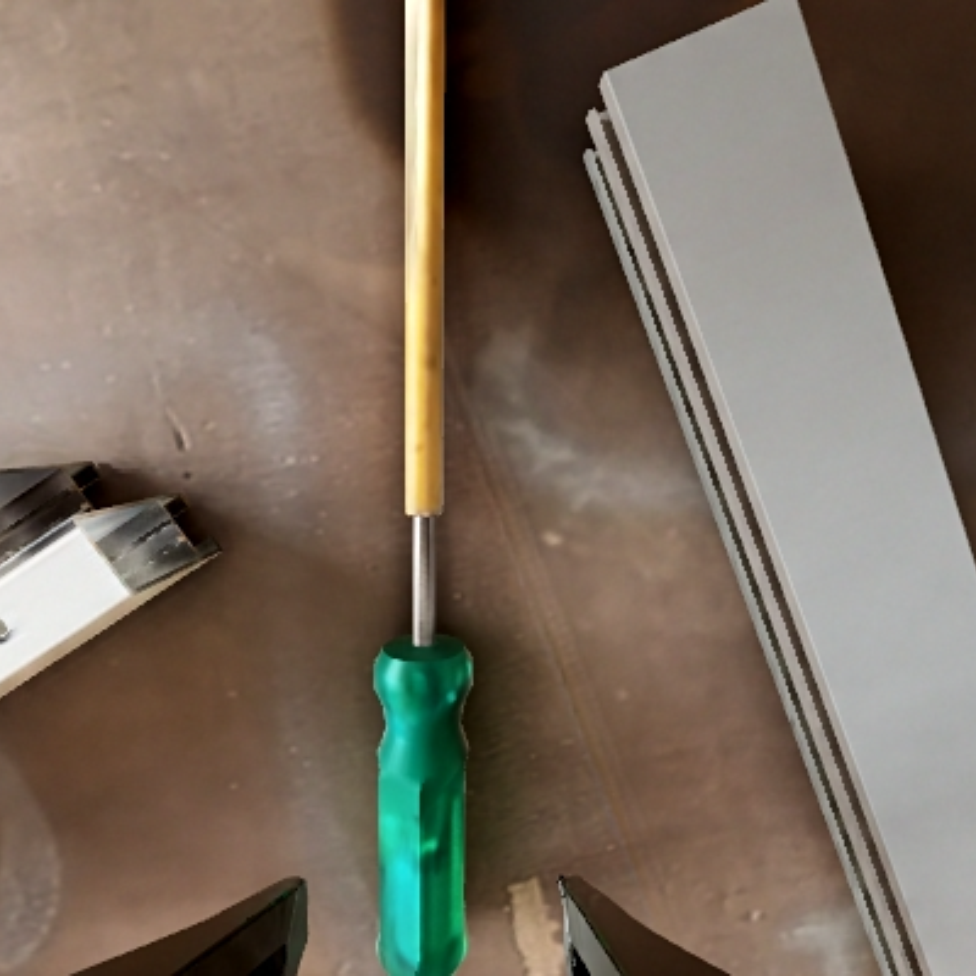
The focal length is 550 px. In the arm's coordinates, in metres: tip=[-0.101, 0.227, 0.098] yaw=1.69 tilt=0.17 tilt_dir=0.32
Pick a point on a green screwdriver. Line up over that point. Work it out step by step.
Green screwdriver: pixel (423, 830)
Where the gripper would land: (440, 837)
Offset right in the image ≈ -0.005 m
Offset up in the image ≈ 0.004 m
Image right, in the arm's axes = (cos(yaw), sin(yaw)) = (cos(1.69), sin(1.69)) = (-0.119, 0.993)
Image up, in the arm's axes = (-sin(yaw), cos(yaw)) = (-0.993, -0.119)
Move = offset right × image right + offset up × image up = -0.005 × (-0.119, 0.993) + 0.004 × (-0.993, -0.119) = (-0.003, -0.005) m
New position = tip + move = (-0.101, 0.227) + (-0.003, -0.005) = (-0.104, 0.222) m
Length of the move = √((-0.003)² + (-0.005)²) = 0.006 m
Lined up to begin with (within 0.02 m)? 0.006 < 0.02, so yes
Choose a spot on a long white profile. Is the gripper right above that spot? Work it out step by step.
Long white profile: pixel (20, 508)
Where the gripper would land: (440, 837)
Offset right in the image ≈ -0.106 m
Offset up in the image ≈ 0.086 m
Image right, in the arm's axes = (cos(yaw), sin(yaw)) = (cos(1.69), sin(1.69)) = (-0.119, 0.993)
Image up, in the arm's axes = (-sin(yaw), cos(yaw)) = (-0.993, -0.119)
Move = offset right × image right + offset up × image up = -0.106 × (-0.119, 0.993) + 0.086 × (-0.993, -0.119) = (-0.073, -0.115) m
New position = tip + move = (-0.101, 0.227) + (-0.073, -0.115) = (-0.174, 0.112) m
Length of the move = √((-0.073)² + (-0.115)²) = 0.136 m
Lined up (within 0.02 m)? 0.136 ≥ 0.02, so no
